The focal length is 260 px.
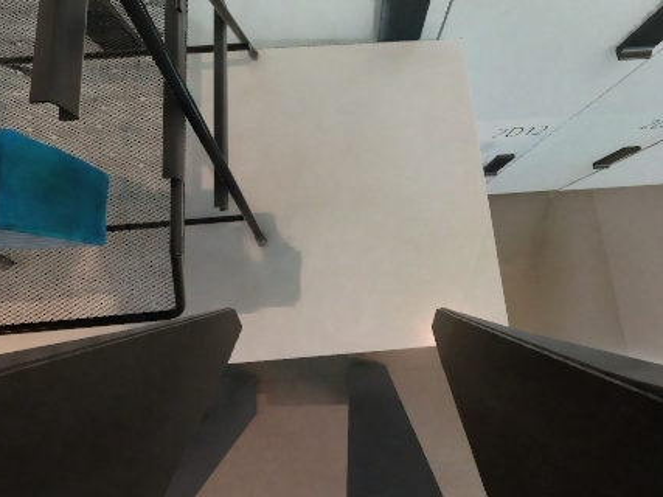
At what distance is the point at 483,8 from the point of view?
316 millimetres

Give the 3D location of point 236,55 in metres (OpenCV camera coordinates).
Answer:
(-0.122, -0.258, 0.355)

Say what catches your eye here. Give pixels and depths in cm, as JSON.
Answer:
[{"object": "black mesh rack", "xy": [55, 34], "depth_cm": 10.8}]

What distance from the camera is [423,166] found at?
0.31 metres

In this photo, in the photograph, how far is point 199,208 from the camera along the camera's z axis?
1.070ft

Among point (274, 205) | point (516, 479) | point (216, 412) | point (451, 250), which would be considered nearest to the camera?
point (516, 479)

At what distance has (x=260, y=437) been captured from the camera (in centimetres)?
99.1

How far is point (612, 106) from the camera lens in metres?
0.49

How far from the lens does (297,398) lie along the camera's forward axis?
3.278 feet

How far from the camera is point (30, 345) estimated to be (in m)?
0.32

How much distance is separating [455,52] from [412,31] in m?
0.07

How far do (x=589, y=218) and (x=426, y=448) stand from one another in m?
1.17

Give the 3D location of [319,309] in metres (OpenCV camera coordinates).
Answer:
(-0.011, 0.070, 0.296)

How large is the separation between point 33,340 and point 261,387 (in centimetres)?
82.4

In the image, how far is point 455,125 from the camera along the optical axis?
31.5 cm

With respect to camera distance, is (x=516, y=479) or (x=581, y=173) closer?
(x=516, y=479)

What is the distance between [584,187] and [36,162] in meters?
1.50

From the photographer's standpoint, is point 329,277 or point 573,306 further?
point 573,306
